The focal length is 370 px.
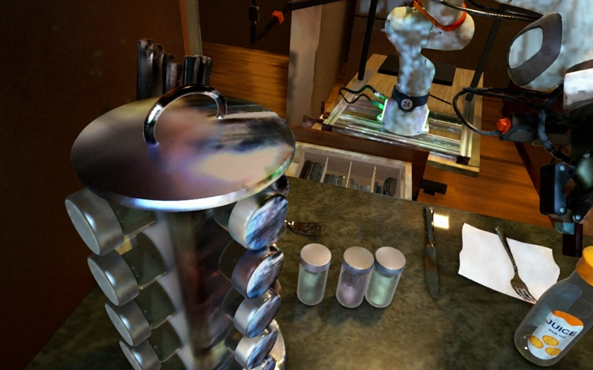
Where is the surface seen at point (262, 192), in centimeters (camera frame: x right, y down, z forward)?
(-2.4, 0.5, 25.8)

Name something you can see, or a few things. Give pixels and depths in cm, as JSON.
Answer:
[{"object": "silver spice rack", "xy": [231, 141], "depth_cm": 27.6}, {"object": "clear bottle", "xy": [575, 311], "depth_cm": 43.9}, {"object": "fork", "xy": [298, 227], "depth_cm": 68.4}, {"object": "spice jar", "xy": [256, 267], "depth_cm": 28.4}]

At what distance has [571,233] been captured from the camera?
416 millimetres

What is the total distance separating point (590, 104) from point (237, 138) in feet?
1.345

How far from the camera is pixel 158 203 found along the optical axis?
0.734ft

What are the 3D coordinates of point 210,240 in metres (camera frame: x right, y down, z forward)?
(-0.065, 0.042, 0.283)

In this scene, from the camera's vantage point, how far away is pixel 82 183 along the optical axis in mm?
240

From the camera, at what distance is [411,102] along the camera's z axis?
1.200 meters

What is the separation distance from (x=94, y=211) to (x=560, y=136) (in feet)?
1.835

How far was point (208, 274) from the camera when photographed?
30.1cm

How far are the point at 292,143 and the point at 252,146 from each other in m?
0.033

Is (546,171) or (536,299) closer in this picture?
(546,171)

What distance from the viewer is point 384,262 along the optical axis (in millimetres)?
518

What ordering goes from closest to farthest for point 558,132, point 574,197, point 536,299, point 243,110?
point 243,110, point 574,197, point 558,132, point 536,299

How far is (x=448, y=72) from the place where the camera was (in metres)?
1.846

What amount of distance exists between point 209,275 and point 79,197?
0.114 metres

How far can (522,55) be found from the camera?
508 mm
